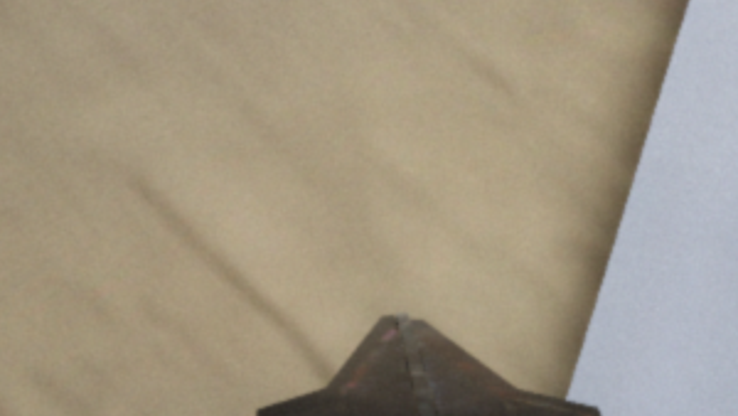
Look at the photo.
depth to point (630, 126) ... 201 millimetres
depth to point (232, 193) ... 193 millimetres
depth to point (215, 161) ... 196 millimetres
